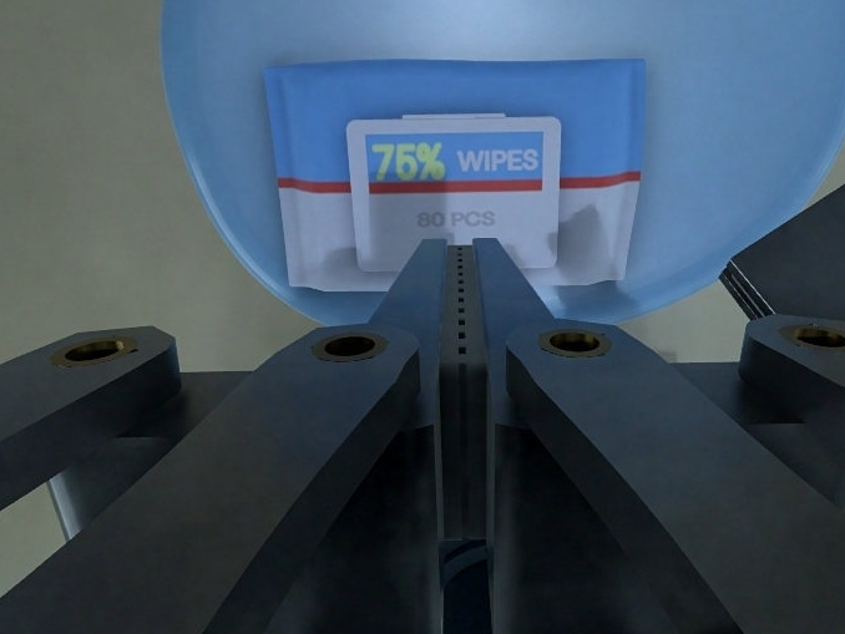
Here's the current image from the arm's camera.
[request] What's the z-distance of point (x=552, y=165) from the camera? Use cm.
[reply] About 22.1 cm
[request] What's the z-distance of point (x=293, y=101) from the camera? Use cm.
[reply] About 22.8 cm
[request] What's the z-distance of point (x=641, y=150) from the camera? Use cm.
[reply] About 25.4 cm
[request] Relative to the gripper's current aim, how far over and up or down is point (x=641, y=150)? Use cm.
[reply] 8.4 cm to the right / 1.7 cm up
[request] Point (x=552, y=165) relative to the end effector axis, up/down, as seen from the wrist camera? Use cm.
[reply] 1.4 cm up
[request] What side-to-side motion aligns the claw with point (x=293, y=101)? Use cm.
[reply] 6.7 cm to the left
